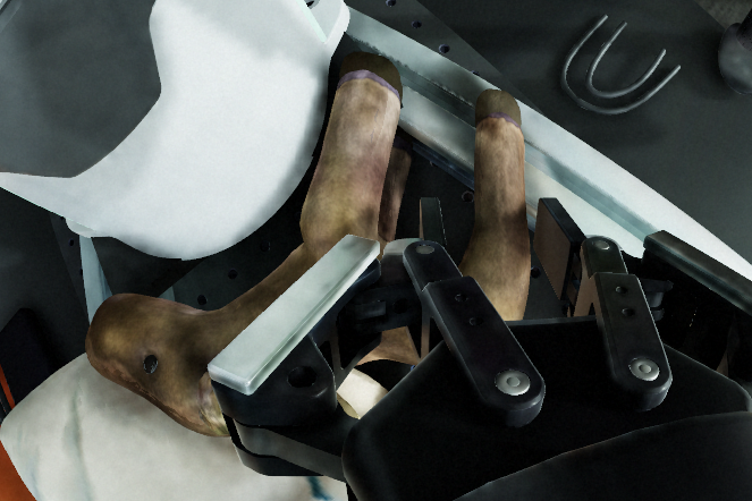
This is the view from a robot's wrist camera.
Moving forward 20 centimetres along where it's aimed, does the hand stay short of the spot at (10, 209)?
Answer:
No
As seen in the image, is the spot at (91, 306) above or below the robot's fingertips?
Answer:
The spot at (91, 306) appears below the robot's fingertips in the image.
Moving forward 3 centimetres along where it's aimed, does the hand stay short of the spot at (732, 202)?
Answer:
Yes
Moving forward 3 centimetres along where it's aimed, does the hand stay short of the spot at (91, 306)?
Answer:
No
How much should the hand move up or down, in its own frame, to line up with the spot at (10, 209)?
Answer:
The gripper's vertical error to the spot at (10, 209), expressed in its own frame, is 5.4 centimetres down.
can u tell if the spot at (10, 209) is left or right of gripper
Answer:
Left, as far as I can tell.
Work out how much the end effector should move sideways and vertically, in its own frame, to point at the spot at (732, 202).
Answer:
The gripper should go 16.2 centimetres right and 1.3 centimetres down.
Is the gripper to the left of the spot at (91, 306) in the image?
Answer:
No
